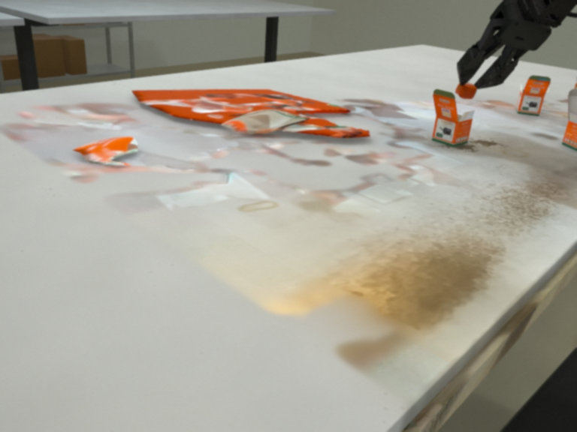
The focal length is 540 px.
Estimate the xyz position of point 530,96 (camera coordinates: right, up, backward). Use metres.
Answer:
(0.556, 0.275, -1.247)

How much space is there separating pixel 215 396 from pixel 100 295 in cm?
17.0

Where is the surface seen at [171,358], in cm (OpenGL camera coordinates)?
(-9.3, -11.3, -43.0)

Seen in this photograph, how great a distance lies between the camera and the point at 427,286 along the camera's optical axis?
21.80 inches

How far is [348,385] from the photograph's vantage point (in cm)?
41.5

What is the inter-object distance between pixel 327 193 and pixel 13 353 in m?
0.452

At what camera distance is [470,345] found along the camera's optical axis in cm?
47.0

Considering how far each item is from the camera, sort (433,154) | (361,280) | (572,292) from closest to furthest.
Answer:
(361,280) → (433,154) → (572,292)

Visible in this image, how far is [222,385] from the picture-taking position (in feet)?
1.336

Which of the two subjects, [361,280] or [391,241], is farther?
[391,241]

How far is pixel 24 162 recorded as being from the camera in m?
0.788

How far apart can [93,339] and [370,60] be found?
1.592m

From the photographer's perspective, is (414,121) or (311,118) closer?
(311,118)

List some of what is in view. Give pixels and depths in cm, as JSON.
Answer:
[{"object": "small orange fragment", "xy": [95, 154], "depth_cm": 81.0}, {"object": "orange package", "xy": [471, 90], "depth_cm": 98.9}, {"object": "orange box", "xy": [539, 83], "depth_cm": 120.8}, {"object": "flat orange sheet", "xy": [170, 105], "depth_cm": 108.0}]

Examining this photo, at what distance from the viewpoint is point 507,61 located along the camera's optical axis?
36.74 inches

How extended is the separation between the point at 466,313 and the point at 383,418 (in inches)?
6.71

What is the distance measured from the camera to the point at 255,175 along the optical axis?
803mm

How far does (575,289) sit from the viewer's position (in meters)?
2.255
